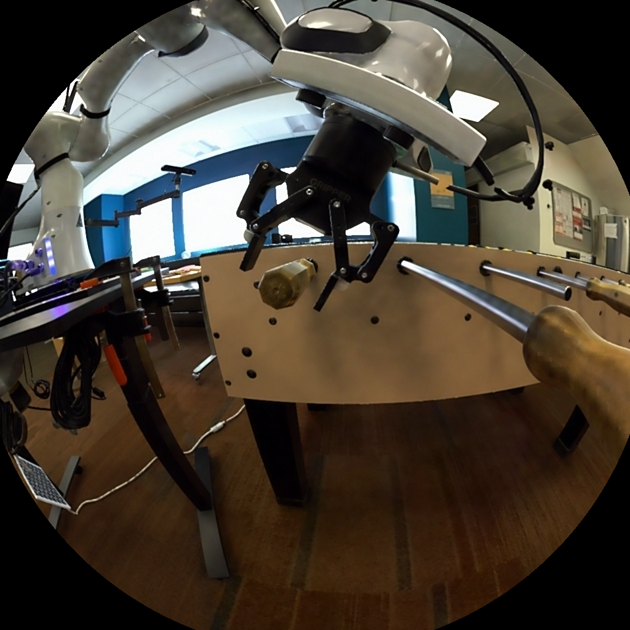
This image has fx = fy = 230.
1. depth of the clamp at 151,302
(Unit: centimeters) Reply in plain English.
The camera is separated from the clamp at 151,302 by 46.9 cm.
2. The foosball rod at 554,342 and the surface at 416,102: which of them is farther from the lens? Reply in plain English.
As for the foosball rod at 554,342 and the surface at 416,102, the farther away is the surface at 416,102.
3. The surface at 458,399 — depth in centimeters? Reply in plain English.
From the viewpoint of this photo, the surface at 458,399 is 111.1 cm away.
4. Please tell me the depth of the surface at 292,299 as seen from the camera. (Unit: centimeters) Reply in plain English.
Relative to the camera, the surface at 292,299 sits at a depth of 19.0 cm.
